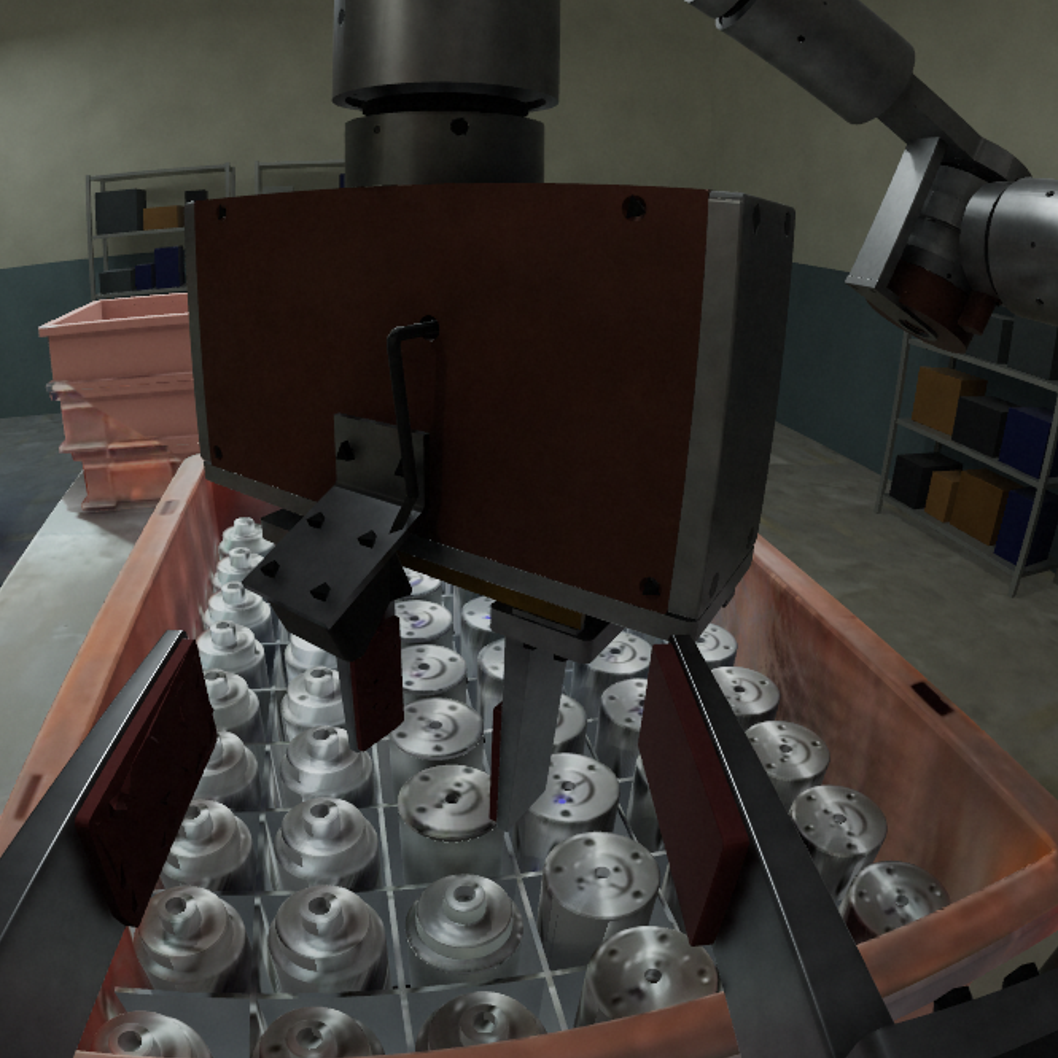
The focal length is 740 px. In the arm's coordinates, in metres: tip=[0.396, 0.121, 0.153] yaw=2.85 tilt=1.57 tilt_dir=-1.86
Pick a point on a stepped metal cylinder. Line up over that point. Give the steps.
Stepped metal cylinder: at (325, 920)
Going straight down, the gripper lands at: (438, 1053)
Offset right in the image ≈ -0.036 m
Offset up in the image ≈ 0.040 m
Image right, in the arm's axes = (cos(yaw), sin(yaw)) = (cos(2.85), sin(2.85)) = (-0.958, 0.287)
Image up, in the arm's axes = (-sin(yaw), cos(yaw)) = (-0.287, -0.958)
Move = offset right × image right + offset up × image up = -0.036 × (-0.958, 0.287) + 0.040 × (-0.287, -0.958) = (0.023, -0.049) m
Target = tip + move = (0.396, 0.121) + (0.023, -0.049) = (0.419, 0.072) m
Length of the move = √(0.023² + (-0.049)²) = 0.054 m
Lined up before moving (within 0.02 m)? 0.054 ≥ 0.02, so no
